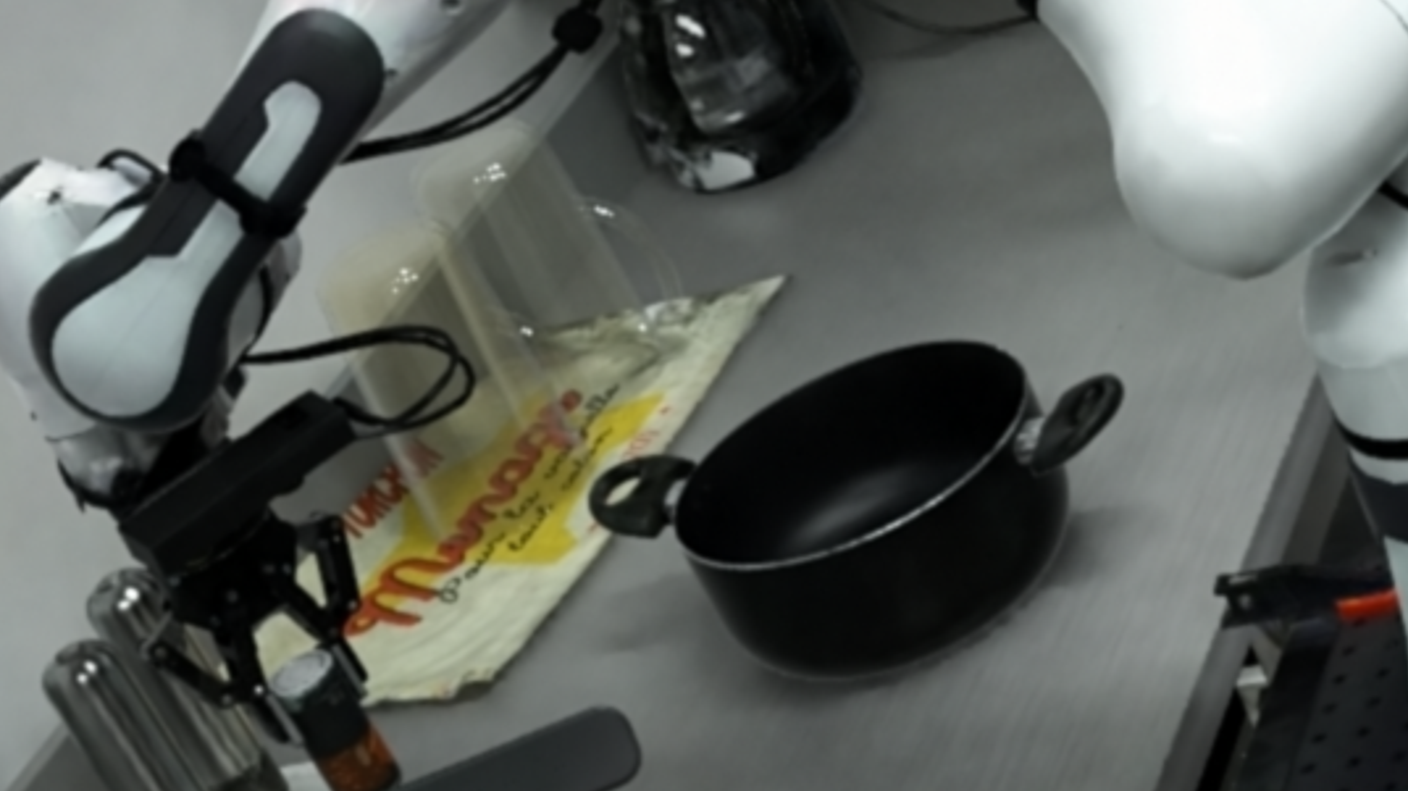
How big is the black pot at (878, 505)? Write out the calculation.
Real size ≈ 28.4 cm
Edges: (704, 591), (1118, 408)
Size in the image = sqrt((1118 - 704)^2 + (591 - 408)^2) = 453 px
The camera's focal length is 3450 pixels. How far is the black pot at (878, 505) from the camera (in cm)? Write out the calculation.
Depth = focal length * real size / size in the image = 3450 * 28.4 / 453 = 216.3 cm
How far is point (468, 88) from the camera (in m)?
2.824
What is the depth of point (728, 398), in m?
2.555
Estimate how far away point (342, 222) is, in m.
2.641
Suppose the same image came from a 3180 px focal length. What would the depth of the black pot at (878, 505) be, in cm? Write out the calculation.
Depth = focal length * real size / size in the image = 3180 * 28.4 / 453 = 199.4 cm
